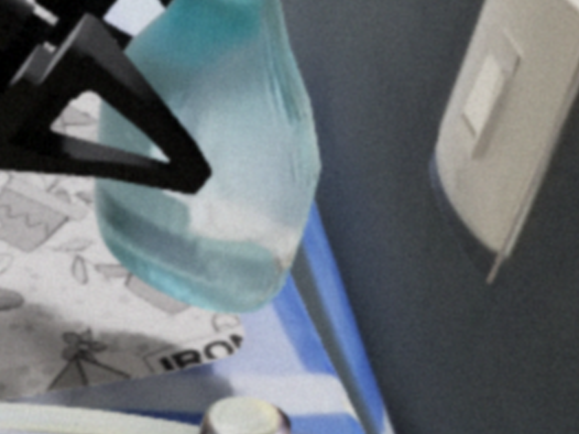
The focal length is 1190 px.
- What is the depth separation between the surface at (500, 58) and the surface at (7, 243), the farther of the two, in mm?
- I'd say 135 mm.
- Along the viewing direction, how far away is the turquoise spray bottle at (241, 252), in mm?
- The turquoise spray bottle at (241, 252) sits about 455 mm away.
- So how far away from us is the surface at (69, 73) in this picture, in mm?
- 386 mm or so.
